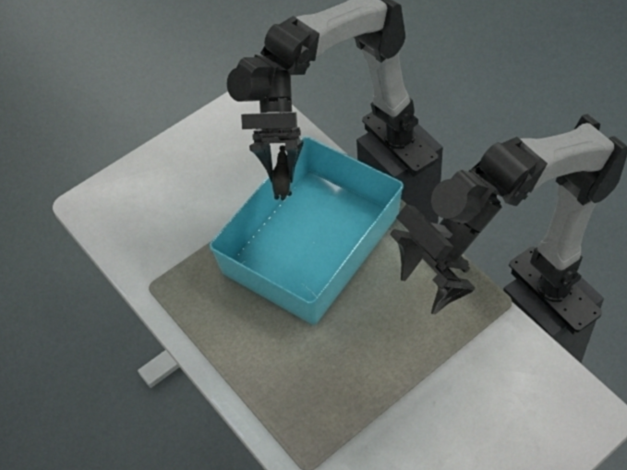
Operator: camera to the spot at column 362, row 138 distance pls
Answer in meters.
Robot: about 2.14 meters
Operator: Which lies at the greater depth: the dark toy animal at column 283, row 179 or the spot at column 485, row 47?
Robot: the spot at column 485, row 47
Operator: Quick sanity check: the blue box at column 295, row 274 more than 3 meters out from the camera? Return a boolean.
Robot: false
